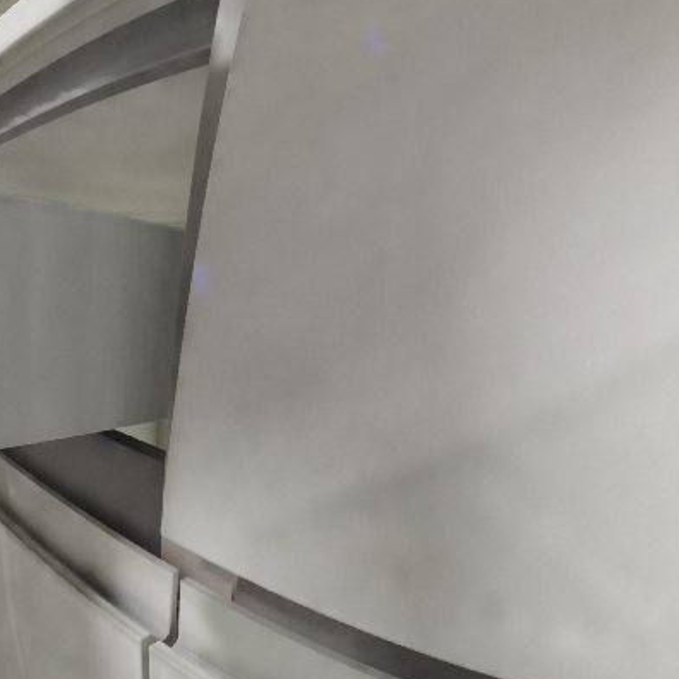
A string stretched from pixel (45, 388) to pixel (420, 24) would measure fourteen centimetres.
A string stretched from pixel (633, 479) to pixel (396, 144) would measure eight centimetres.
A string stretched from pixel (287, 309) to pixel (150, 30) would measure fourteen centimetres.
